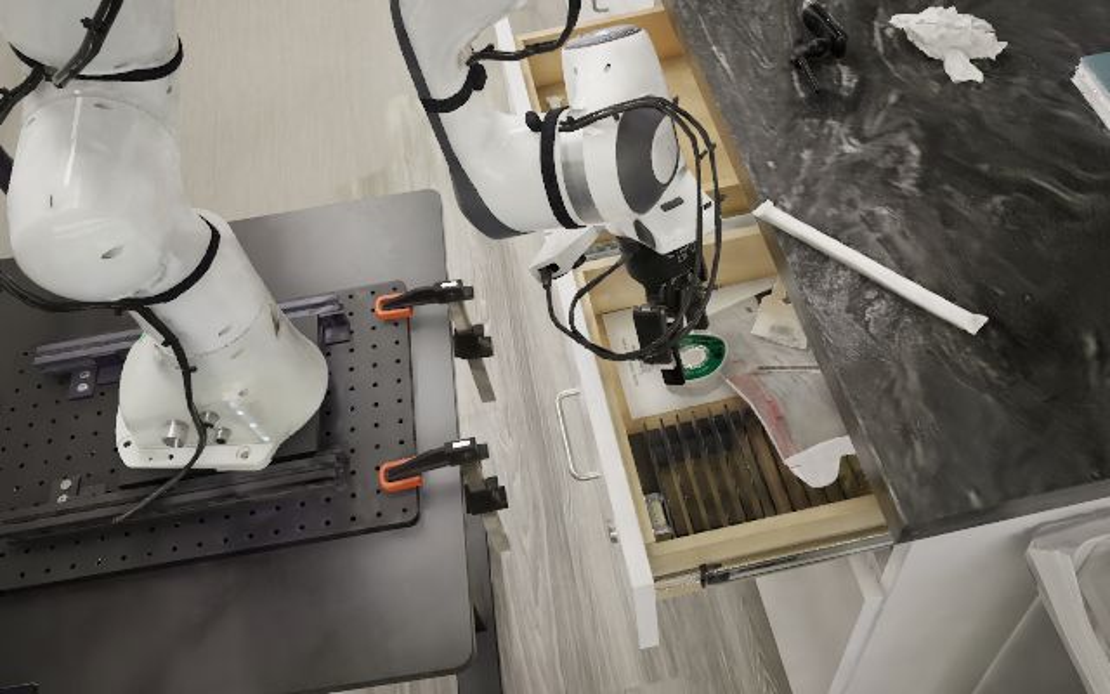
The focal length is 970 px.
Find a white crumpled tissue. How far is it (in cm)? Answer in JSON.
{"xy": [933, 28], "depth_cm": 103.8}
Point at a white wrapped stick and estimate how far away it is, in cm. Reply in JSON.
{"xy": [956, 320], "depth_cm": 85.9}
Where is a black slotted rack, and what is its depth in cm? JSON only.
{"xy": [651, 455], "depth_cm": 97.2}
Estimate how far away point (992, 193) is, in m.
0.952
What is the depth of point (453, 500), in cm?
95.2
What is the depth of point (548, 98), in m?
1.328
